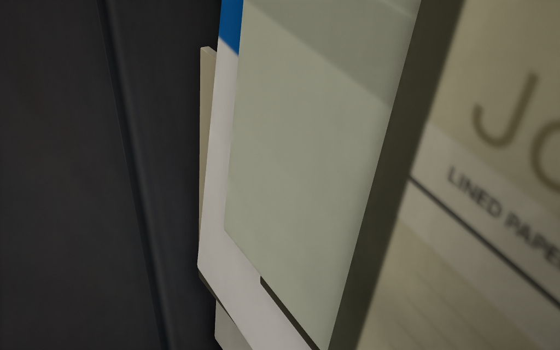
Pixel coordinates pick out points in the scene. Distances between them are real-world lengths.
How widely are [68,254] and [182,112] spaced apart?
2.79 inches

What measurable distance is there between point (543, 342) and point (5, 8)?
19.7cm

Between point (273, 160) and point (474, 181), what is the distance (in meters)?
0.071

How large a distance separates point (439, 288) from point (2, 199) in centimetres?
17.0

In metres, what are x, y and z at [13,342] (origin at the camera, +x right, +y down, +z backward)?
(-0.100, 0.063, -0.243)

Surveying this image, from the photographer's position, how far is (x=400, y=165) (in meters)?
0.120

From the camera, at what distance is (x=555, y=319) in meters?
0.099

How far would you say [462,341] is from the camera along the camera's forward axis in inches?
4.65

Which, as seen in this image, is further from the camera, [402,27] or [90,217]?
[90,217]

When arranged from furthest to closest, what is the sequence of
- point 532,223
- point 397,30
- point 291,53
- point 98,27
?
point 98,27 → point 291,53 → point 397,30 → point 532,223

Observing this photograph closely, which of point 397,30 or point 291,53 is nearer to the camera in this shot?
point 397,30

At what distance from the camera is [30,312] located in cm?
24.4

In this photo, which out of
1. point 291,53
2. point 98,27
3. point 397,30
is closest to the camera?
point 397,30

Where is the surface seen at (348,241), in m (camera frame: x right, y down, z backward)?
(0.016, 0.015, -0.148)

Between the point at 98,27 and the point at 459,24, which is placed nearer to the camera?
the point at 459,24

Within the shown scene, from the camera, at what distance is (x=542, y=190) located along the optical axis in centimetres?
9.5

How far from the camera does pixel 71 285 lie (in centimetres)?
25.0

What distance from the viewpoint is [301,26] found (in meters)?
0.143

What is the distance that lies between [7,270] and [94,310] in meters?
0.039

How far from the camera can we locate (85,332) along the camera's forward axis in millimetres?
257

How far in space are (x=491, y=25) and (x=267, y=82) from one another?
0.244 feet

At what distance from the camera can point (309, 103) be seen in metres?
0.148

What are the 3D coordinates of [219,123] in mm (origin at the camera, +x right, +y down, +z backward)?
(-19, -17, -208)
